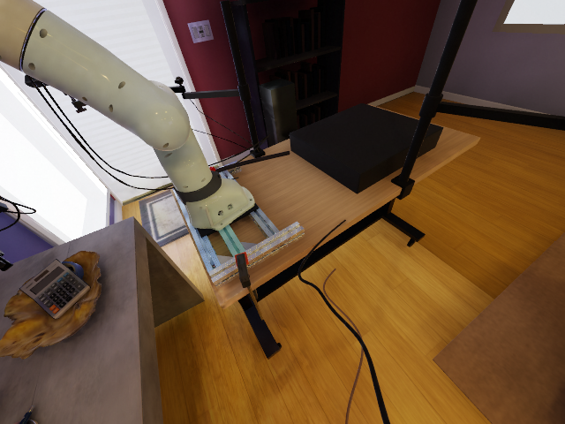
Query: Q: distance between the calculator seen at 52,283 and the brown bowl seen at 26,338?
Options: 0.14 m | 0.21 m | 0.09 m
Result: 0.14 m
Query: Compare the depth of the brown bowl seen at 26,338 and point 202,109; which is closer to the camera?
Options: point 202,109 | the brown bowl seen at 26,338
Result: the brown bowl seen at 26,338
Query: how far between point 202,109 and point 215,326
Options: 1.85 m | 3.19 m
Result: 1.85 m
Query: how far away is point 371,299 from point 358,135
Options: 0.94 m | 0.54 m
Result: 0.94 m
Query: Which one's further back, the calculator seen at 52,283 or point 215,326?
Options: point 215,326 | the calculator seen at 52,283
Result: point 215,326
